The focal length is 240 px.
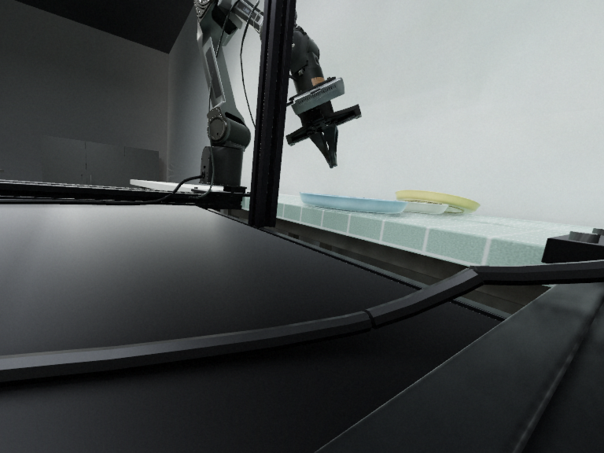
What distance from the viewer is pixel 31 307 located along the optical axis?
72 mm

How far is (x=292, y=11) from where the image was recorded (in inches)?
12.02

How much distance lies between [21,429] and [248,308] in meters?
0.066

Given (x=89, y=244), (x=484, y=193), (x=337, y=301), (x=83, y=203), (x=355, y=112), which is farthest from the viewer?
(x=484, y=193)

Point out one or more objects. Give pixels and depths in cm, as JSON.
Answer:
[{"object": "blue plate", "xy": [329, 199], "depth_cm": 37.5}, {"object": "yellow plate", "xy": [436, 198], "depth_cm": 60.4}]

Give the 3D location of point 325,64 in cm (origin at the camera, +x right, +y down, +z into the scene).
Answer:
(8.6, -78.2, 119.6)

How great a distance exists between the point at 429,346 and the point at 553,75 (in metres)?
0.882

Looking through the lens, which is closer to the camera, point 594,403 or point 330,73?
point 594,403

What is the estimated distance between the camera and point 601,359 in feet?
0.209

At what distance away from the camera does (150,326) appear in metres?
0.074

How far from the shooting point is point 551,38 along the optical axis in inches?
26.53

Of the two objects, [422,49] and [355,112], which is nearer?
[355,112]

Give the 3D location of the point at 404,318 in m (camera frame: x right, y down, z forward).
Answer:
(0.031, 0.029, 0.084)

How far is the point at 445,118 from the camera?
2.738 ft

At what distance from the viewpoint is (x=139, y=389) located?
0.169 ft

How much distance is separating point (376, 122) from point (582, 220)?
24.90 inches

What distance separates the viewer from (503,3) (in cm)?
73.4

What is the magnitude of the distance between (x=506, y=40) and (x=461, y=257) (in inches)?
31.67
